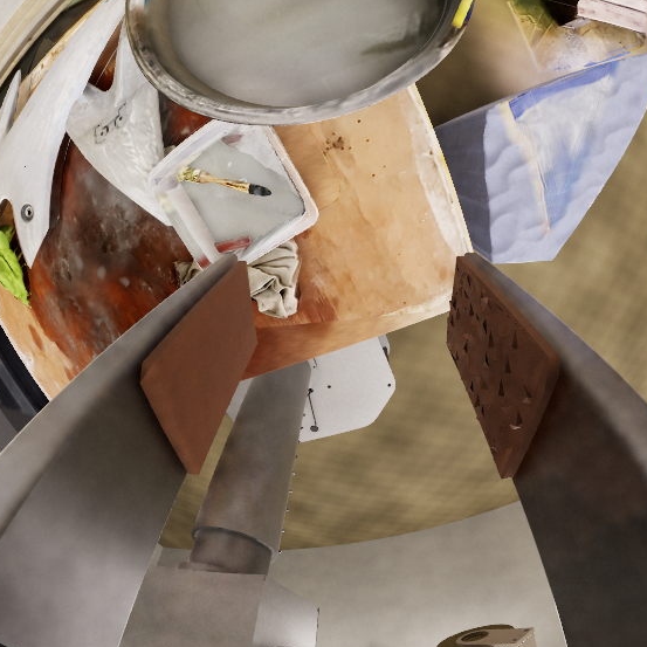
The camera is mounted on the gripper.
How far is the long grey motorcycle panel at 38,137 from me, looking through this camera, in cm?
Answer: 34.8
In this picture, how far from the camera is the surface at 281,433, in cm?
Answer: 68.7
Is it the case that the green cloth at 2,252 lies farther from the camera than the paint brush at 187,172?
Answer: Yes.
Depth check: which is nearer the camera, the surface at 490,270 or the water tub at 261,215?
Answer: surface at 490,270
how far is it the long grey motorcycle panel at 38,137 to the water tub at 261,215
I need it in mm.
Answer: 413
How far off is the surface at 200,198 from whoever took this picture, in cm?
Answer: 42.0
